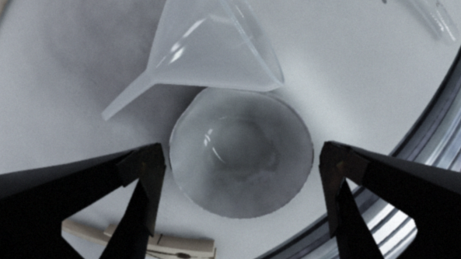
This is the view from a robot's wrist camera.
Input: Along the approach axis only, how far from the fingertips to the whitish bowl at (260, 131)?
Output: 2.2 cm
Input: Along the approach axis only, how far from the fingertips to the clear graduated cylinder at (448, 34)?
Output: 2.2 cm
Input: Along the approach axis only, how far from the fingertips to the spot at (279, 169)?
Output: 1.1 cm
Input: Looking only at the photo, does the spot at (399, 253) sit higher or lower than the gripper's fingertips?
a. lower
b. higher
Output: a. lower
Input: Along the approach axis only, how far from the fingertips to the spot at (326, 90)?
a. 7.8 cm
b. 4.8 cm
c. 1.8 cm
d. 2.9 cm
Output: d. 2.9 cm
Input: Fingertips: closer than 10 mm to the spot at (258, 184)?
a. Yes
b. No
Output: b. No
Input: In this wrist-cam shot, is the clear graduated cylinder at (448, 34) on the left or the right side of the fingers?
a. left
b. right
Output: b. right
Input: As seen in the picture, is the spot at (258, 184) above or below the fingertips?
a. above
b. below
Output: b. below
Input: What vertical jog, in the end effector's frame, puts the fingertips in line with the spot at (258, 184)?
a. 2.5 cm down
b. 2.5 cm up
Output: a. 2.5 cm down
